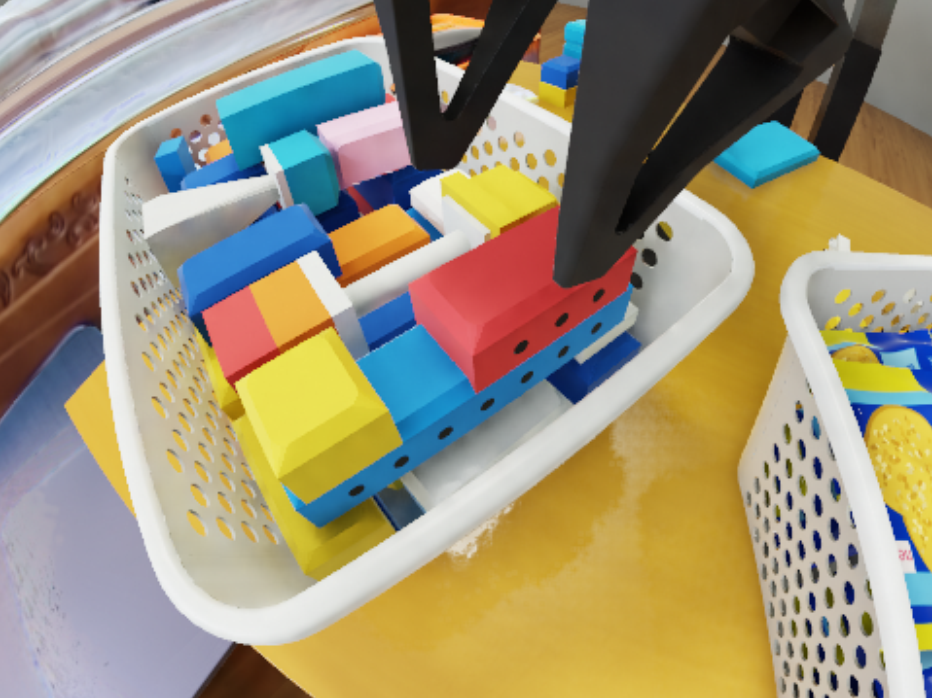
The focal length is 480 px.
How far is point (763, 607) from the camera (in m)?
0.164
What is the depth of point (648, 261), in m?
0.269
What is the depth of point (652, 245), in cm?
18.8
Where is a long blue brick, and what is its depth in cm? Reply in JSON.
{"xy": [419, 385], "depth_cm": 13.2}
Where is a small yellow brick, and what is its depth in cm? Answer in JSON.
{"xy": [288, 397], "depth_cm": 10.5}
